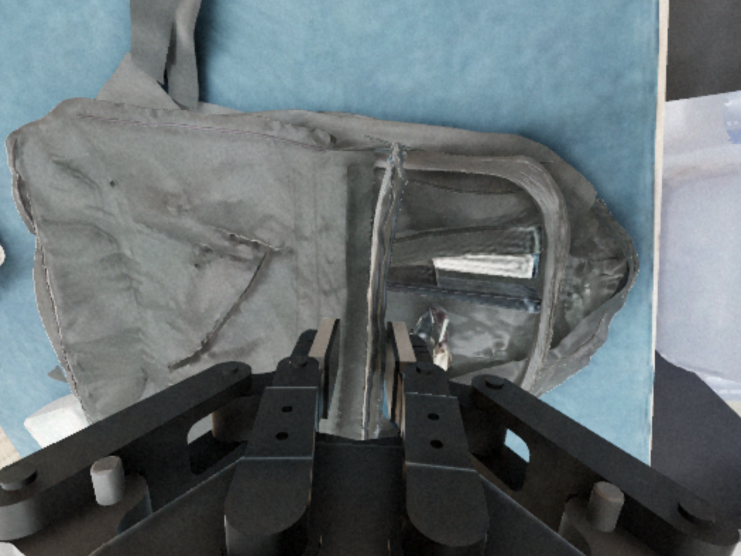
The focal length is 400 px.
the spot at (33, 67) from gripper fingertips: 0.371 meters
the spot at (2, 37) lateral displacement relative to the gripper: Left: 0.284 meters
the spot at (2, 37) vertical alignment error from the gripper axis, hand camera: Up: 0.162 meters
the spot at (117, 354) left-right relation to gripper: Left
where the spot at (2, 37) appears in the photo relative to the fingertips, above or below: Above
